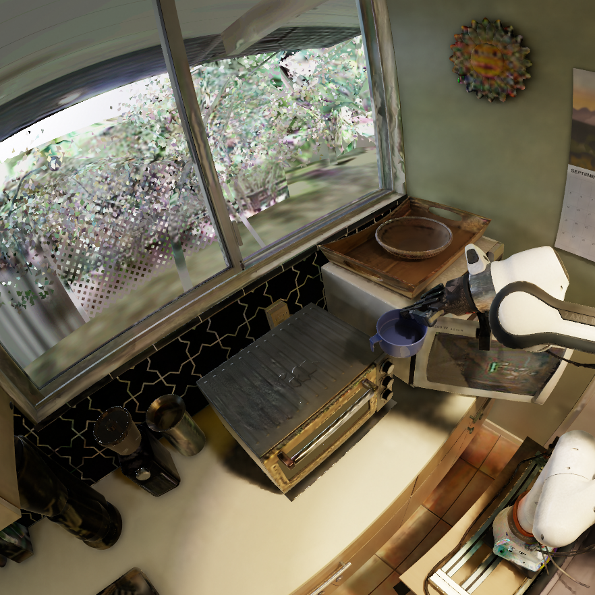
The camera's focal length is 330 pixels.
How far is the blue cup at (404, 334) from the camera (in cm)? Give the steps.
Actual size ≈ 10.6 cm
Opposite edges: (376, 326), (424, 341)
Apparent size = √((424 - 376)² + (341 - 326)²) = 50 px
Distance = focal length · actual size / apparent size = 330 · 10.6 / 50 = 70.0 cm
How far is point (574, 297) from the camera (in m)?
0.959
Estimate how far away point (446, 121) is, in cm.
102.9
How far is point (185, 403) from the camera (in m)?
0.981
